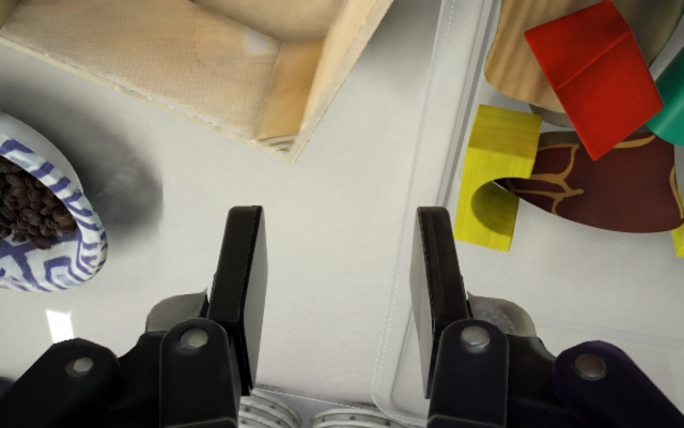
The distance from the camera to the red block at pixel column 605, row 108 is 10.7 inches.
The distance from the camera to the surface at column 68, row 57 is 10.8 inches.
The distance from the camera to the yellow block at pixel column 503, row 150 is 12.4 inches.
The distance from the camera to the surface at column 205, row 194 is 16.6 inches.
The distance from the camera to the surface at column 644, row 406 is 4.8 inches.
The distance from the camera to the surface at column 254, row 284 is 6.2 inches.
